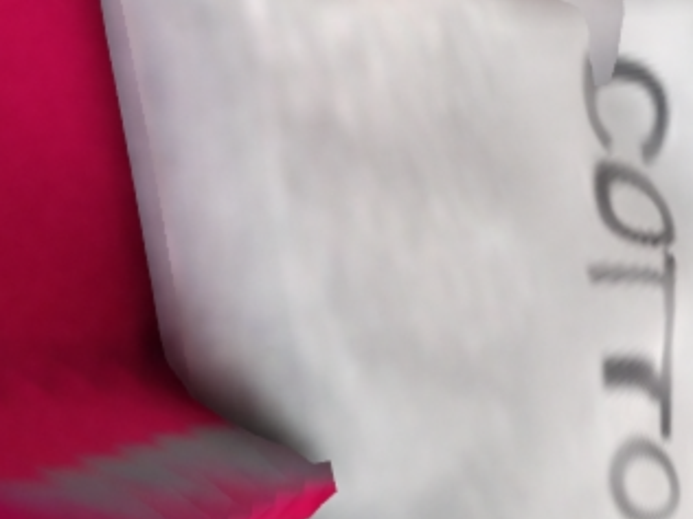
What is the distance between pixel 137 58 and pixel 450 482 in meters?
0.074

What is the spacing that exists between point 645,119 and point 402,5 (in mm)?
101

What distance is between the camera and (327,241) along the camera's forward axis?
13.7 centimetres

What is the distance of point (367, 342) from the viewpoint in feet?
0.466

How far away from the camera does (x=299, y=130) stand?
5.23 inches

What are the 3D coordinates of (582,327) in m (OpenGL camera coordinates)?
(0.041, -0.012, -0.179)

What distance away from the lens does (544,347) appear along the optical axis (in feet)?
0.556

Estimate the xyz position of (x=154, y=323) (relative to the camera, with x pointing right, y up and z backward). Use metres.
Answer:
(-0.025, -0.009, -0.140)

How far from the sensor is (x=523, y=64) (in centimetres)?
17.9

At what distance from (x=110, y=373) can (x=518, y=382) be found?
0.065m

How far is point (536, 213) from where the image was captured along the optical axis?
0.568ft

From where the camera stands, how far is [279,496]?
0.421 ft

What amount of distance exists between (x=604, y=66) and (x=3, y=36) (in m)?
0.134

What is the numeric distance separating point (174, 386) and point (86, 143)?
1.30 inches

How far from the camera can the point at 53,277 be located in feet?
0.419

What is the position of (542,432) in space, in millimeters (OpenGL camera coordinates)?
(32, -28, -169)

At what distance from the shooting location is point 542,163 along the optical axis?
18.0 cm
